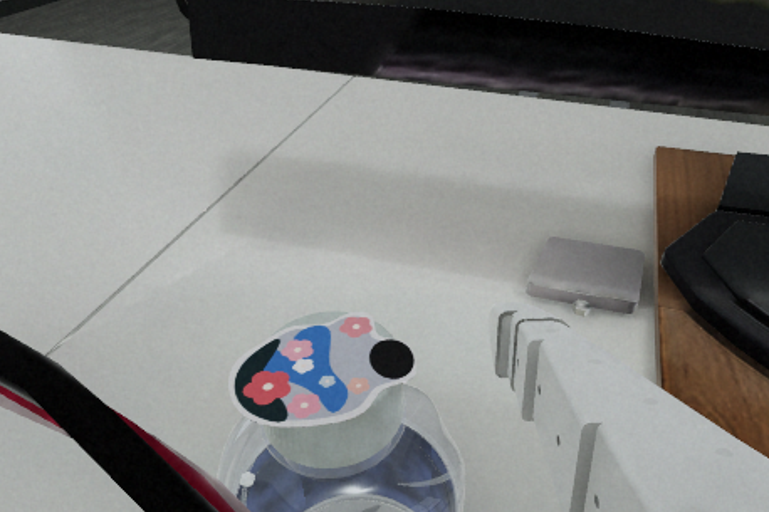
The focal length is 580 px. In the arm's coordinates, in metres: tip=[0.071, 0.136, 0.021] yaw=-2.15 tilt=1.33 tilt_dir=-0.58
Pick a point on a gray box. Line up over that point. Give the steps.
Gray box: pixel (613, 291)
Going straight down, the gripper lands at: (408, 374)
Gap right in the picture ~ 0.111 m
Gap up in the picture ~ 0.156 m
Picture right, in the arm's axes = (cos(yaw), sin(yaw)) = (cos(-2.15), sin(-2.15)) = (-0.547, -0.837)
Picture up, in the arm's axes = (-sin(yaw), cos(yaw)) = (0.837, -0.547)
Move = gap right * picture right + gap up * picture up = 0.111 * (-0.547, -0.837) + 0.156 * (0.837, -0.547) = (0.070, -0.178) m
New position = tip + move = (0.071, 0.136) + (0.070, -0.178) = (0.141, -0.042) m
Distance to move = sqrt(0.070**2 + (-0.178)**2) = 0.191 m
Lined up before the move (within 0.02 m)? 0.191 >= 0.02, so no
